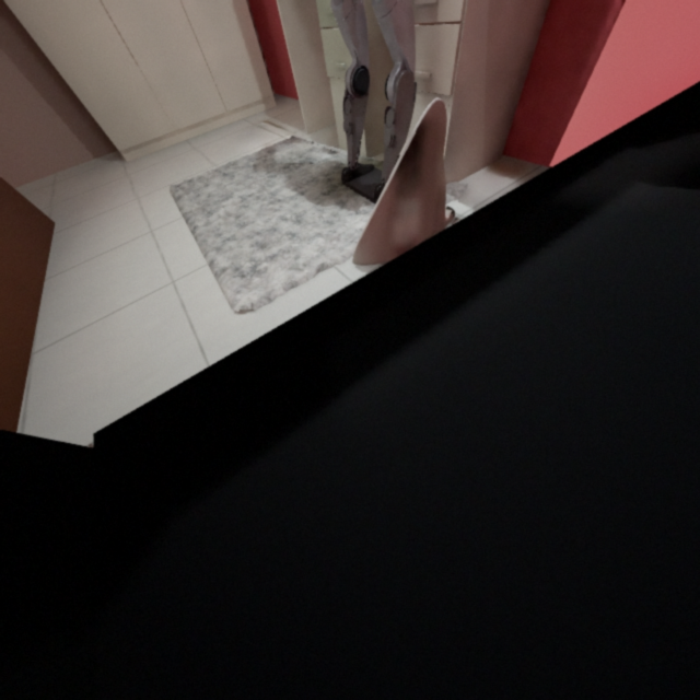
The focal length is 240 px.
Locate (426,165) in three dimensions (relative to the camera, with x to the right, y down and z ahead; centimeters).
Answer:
(23.8, -57.6, 76.5)

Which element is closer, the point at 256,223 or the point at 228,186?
the point at 256,223

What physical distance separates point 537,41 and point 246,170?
1.571 metres

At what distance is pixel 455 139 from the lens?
1.030 m

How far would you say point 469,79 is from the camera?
35.17 inches

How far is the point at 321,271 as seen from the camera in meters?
0.984

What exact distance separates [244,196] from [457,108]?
3.708 ft

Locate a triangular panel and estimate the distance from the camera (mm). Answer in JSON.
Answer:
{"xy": [416, 181], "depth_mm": 776}

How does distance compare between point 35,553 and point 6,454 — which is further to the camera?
point 6,454

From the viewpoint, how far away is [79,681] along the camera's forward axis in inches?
13.83

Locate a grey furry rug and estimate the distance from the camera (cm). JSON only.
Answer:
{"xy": [282, 213], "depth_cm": 123.9}

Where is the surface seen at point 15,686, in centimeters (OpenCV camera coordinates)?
(-41.5, 41.8, 30.4)

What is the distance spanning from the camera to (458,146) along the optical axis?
3.484ft

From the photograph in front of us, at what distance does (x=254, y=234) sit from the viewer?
1.172 meters

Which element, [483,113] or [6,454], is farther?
[483,113]

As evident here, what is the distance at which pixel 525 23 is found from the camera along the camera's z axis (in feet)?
2.860

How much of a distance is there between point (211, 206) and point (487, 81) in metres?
1.424

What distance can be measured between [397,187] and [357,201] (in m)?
0.522

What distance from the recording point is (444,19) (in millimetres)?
789
